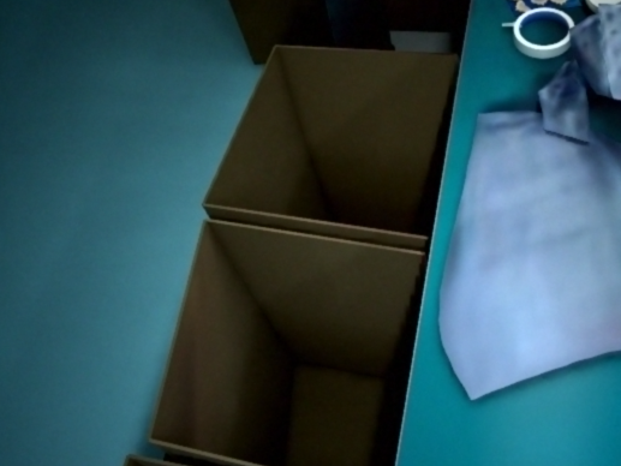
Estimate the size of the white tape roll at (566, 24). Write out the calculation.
True size: about 9.4 cm
Opposite edges: (516, 47), (570, 18)
Size in the image = sqrt((570 - 516)^2 + (47 - 18)^2) = 61 px
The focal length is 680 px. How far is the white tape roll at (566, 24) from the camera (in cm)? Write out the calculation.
Distance = focal length * true size / size in the image = 680 * 9.4 / 61 = 104.8 cm
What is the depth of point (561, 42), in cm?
103.7
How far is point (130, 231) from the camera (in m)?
1.916
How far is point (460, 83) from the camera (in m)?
1.044
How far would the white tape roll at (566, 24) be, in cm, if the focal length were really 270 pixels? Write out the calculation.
Distance = focal length * true size / size in the image = 270 * 9.4 / 61 = 41.6 cm
